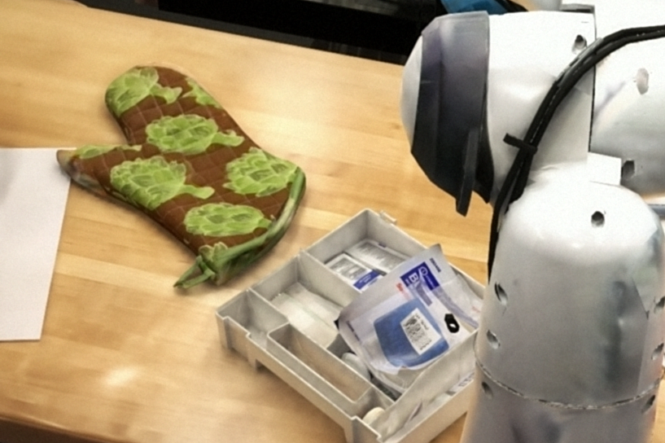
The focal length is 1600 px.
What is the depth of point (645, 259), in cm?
86.5
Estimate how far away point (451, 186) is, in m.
0.925
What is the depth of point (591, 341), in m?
0.864
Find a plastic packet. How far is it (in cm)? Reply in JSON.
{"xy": [416, 310], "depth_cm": 144.5}
